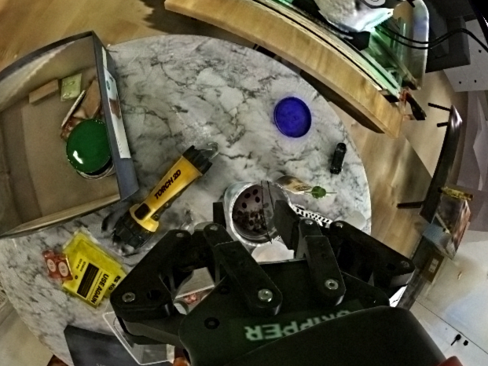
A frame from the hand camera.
**How far do the arm's fingertips sit from the yellow flat packet near (89, 283) (cm)? Reply in plain English.**
Measured from the fingertips, the yellow flat packet near (89, 283) is 43.6 centimetres away.

**gripper to the grey tumbler near (262, 231) move?? left right up down fwd back
Use cm. Reply in plain English.**
The arm brings its fingertips to the grey tumbler near (262, 231) by translating the gripper 6.0 centimetres to the right, 11.0 centimetres down and 15.7 centimetres forward.

**Could you say whether the spot at (86, 58) or the spot at (223, 175) is closer to the end effector tips? Reply in plain English.**
In the comparison of the spot at (86, 58) and the spot at (223, 175), the gripper's nearest is the spot at (223, 175).

**How far ahead of the fingertips, along the gripper's axis, is the spot at (27, 61) (cm)? Reply in plain English.**
The approach-axis offset between the TCP and the spot at (27, 61) is 15.9 centimetres.

**I need to point straight at the spot at (27, 61). How much left/right, how much up/down (cm)? Reply in plain English.**
Lining up the fingers on the spot at (27, 61) means moving them 33.4 centimetres to the left and 20.1 centimetres up.

